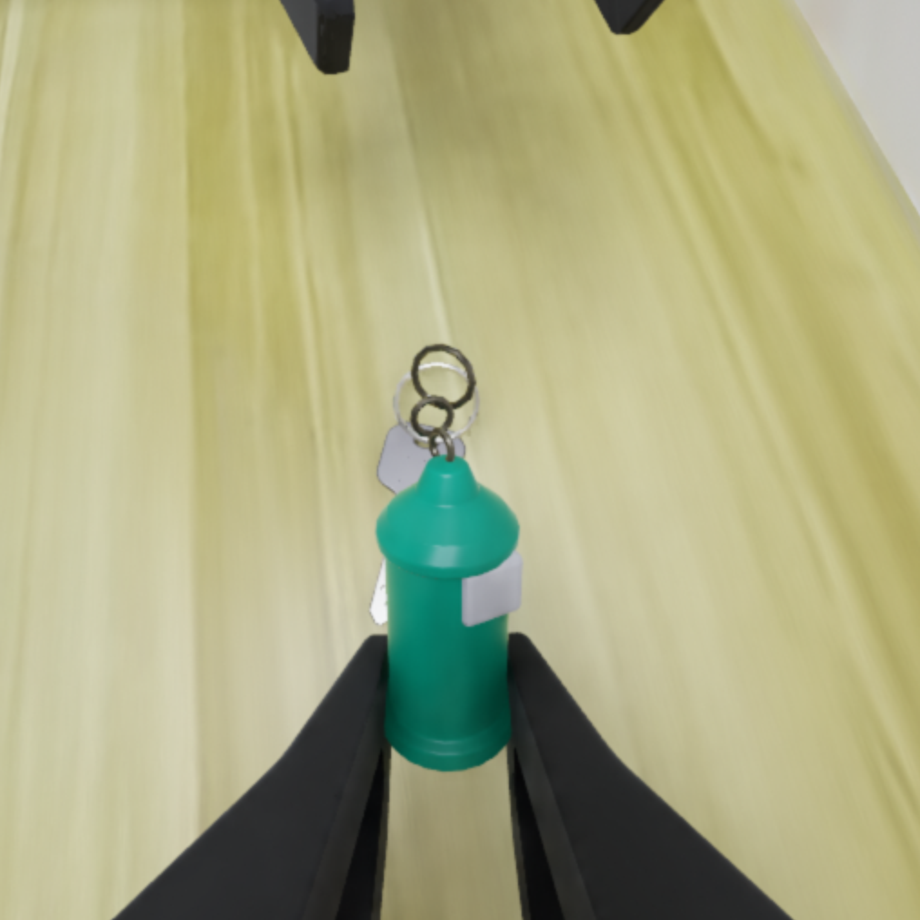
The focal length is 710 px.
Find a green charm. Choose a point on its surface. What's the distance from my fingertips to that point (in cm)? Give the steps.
Where the fingertips would meet: at (447, 667), depth ≈ 10.6 cm
Green charm: at (460, 569), depth ≈ 8.0 cm
Ahead = object depth - fingertip depth = 8.0 - 10.6 = -2.6 cm
Right of the fingertips ≈ 0.1 cm
Down from the fingertips ≈ -2.2 cm
Total distance = sqrt(ahead^2 + right^2 + down^2) = sqrt((-2.6)^2 + 0.1^2 + (-2.2)^2) = 3.4 cm
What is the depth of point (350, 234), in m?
0.27
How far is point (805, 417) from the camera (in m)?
0.23
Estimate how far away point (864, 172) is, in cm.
26.9
